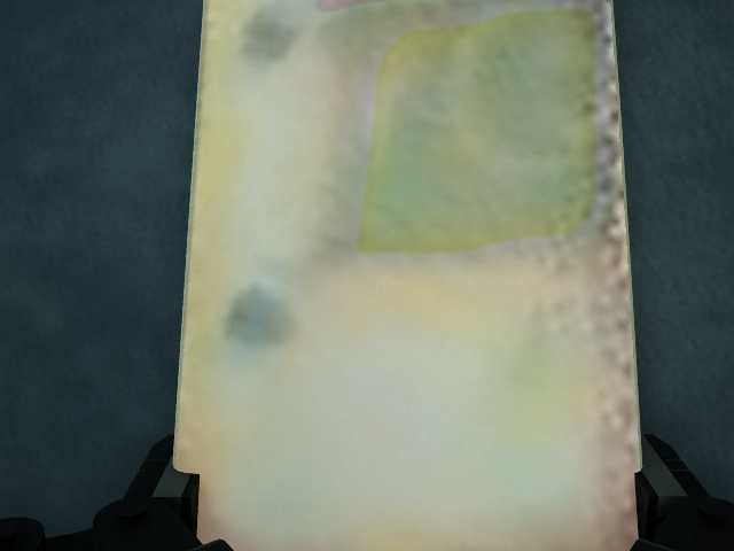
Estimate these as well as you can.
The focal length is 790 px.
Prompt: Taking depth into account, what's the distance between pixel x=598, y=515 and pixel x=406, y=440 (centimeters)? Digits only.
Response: 3.6

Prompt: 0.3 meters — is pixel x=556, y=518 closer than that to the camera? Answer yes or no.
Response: Yes

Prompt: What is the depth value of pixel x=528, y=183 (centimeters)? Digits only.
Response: 15.3

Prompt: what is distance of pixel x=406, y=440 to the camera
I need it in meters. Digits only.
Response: 0.142

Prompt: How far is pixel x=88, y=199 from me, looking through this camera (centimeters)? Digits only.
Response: 20.0

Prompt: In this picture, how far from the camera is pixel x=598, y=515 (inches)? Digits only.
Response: 5.5

